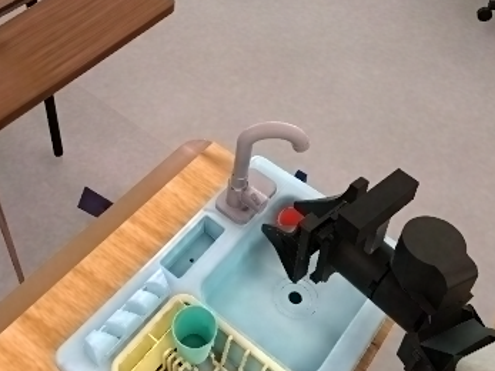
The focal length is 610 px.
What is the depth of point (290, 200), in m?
0.86
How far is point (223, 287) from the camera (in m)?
0.80
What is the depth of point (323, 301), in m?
0.81
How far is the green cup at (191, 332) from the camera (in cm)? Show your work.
Physical span ≈ 6.1 cm
Edge pixels: (182, 357), (202, 306)
Span in the image = √((202 − 182)² + (357 − 306)²) = 55 px
Depth = focal length × physical span ÷ span in the image = 610 × 6.1 ÷ 55 = 67.7 cm
